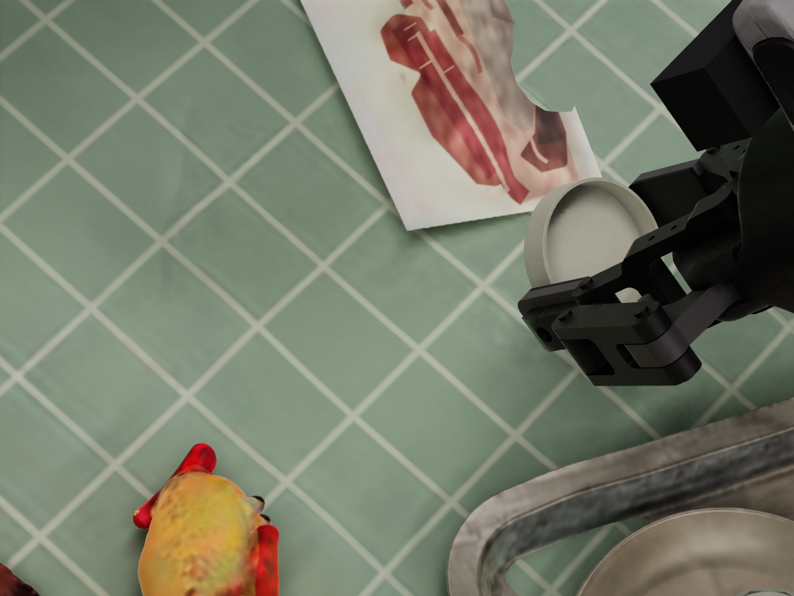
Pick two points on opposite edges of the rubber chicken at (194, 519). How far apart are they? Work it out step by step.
Real span ~ 4.7 cm
Edges: (132, 519), (270, 519)
Apparent span = 270 - 132 = 138 px
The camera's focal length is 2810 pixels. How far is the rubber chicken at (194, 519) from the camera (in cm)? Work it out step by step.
Depth = focal length * real span / apparent span = 2810 * 4.7 / 138 = 95.7 cm
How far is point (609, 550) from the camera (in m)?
0.994
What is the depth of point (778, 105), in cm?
81.1
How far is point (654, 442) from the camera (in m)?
1.016
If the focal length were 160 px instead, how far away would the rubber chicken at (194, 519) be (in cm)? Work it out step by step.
Depth = focal length * real span / apparent span = 160 * 4.7 / 138 = 5.4 cm
